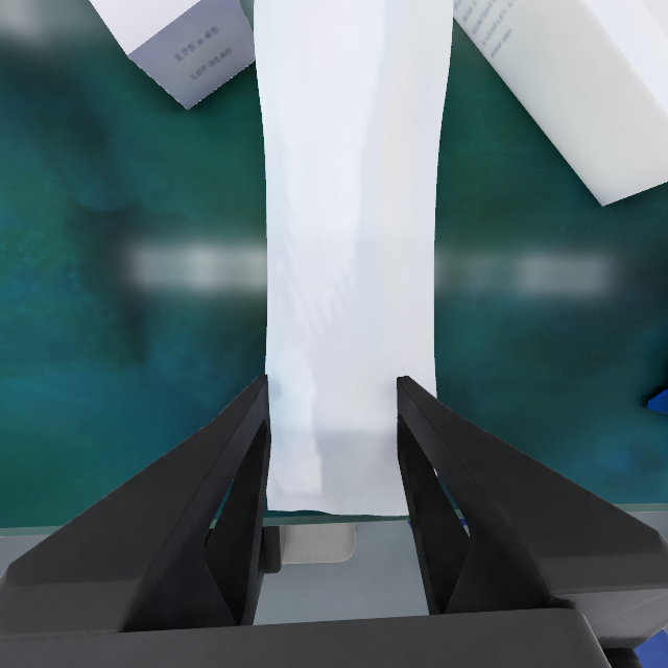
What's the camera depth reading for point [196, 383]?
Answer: 17.3 cm
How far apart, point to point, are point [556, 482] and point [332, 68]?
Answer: 10.5 cm
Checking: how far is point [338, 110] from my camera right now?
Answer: 9.1 cm
